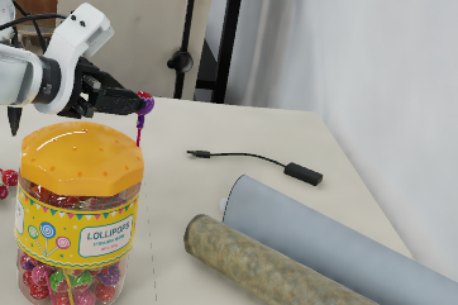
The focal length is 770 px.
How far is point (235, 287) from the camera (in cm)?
103.1
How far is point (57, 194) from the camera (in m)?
0.843
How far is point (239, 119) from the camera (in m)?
1.551
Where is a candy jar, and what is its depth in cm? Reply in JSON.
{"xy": [51, 237], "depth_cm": 87.0}
